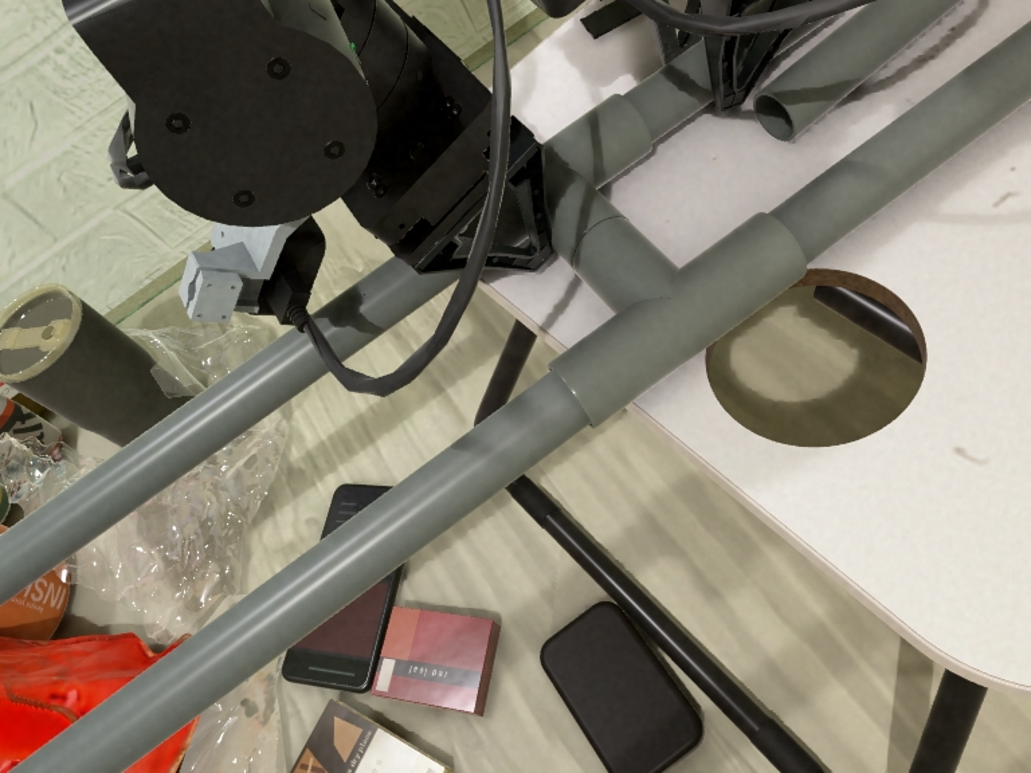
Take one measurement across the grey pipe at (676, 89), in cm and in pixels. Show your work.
True size ≈ 2.6 cm
Edges: (661, 68), (693, 113)
Size in the image = √((693 - 661)² + (113 - 68)²) = 55 px
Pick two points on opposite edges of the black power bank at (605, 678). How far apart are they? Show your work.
True size ≈ 10.4 cm
Edges: (566, 624), (671, 767)
Size in the image = √((671 - 566)² + (767 - 624)²) = 177 px
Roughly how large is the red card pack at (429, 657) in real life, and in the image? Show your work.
True size ≈ 7.8 cm
Edges: (382, 649), (492, 669)
Size in the image = √((492 - 382)² + (669 - 649)²) = 112 px
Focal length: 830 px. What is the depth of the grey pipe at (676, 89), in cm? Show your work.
Depth = focal length · true size / size in the image = 830 · 2.6 / 55 = 39.2 cm
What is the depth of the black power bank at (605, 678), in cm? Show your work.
Depth = focal length · true size / size in the image = 830 · 10.4 / 177 = 48.8 cm
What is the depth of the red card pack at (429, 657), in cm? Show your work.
Depth = focal length · true size / size in the image = 830 · 7.8 / 112 = 57.8 cm
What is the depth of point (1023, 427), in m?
0.288
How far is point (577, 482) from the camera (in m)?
0.606
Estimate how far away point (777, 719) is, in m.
0.491
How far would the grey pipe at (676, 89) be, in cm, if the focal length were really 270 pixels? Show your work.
Depth = focal length · true size / size in the image = 270 · 2.6 / 55 = 12.8 cm
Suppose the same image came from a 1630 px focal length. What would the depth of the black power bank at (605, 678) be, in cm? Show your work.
Depth = focal length · true size / size in the image = 1630 · 10.4 / 177 = 95.8 cm
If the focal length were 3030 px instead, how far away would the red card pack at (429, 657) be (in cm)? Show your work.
Depth = focal length · true size / size in the image = 3030 · 7.8 / 112 = 211.0 cm
